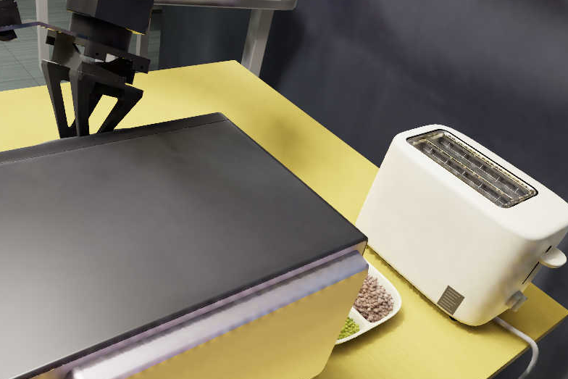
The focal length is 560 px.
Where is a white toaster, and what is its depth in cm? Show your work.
Position in the image: (433, 211)
Opposite edges: (377, 172), (533, 276)
Apparent size = sqrt((533 - 377)^2 + (276 - 172)^2) = 187 px
Actual size ≈ 22.7 cm
Distance from the camera = focal length * actual size / apparent size = 560 * 22.7 / 187 = 68.0 cm
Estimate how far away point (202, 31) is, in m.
2.128
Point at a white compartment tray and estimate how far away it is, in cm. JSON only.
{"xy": [389, 287], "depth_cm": 71.3}
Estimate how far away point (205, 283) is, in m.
0.398
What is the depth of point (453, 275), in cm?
67.7
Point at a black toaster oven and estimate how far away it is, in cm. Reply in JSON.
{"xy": [138, 251], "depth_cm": 41.0}
